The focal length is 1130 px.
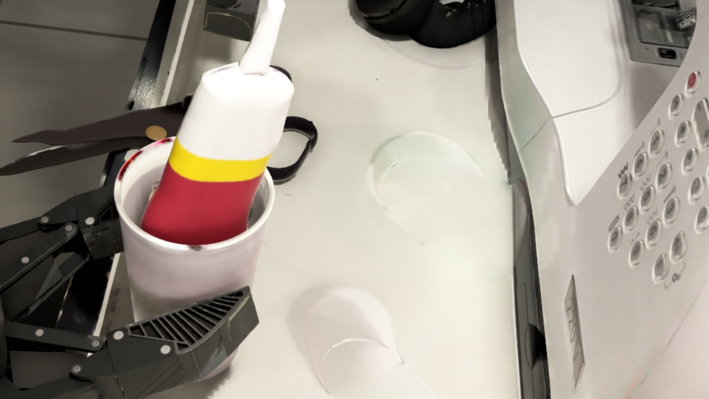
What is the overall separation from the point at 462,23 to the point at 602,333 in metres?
0.331

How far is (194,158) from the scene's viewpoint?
476mm

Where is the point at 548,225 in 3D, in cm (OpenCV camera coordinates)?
(10.8, 1.4, 63.1)

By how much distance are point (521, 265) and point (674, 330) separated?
20.8 cm

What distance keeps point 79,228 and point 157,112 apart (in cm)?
15.2

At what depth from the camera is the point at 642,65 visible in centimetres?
68.5

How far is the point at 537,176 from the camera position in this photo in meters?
0.665

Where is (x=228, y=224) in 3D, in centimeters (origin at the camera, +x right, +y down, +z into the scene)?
(-5.8, 1.2, 51.5)

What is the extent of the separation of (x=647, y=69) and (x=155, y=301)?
33.3 cm

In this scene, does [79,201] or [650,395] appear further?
[79,201]

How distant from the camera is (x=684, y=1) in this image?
0.736m

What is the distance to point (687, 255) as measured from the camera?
458 millimetres

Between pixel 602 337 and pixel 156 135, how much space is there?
30.4cm

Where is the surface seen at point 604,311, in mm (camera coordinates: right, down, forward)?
(115, 52, 521)

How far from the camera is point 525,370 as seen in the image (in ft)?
2.025

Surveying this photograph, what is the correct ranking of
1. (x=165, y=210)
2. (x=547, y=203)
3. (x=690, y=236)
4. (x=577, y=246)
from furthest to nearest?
(x=547, y=203) > (x=577, y=246) > (x=165, y=210) > (x=690, y=236)

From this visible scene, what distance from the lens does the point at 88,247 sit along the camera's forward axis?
0.569 m

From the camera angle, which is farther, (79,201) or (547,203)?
(547,203)

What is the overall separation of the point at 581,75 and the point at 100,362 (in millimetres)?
332

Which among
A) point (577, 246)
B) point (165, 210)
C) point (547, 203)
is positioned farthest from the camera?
point (547, 203)

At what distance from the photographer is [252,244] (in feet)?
1.717

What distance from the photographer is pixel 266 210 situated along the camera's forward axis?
0.521m
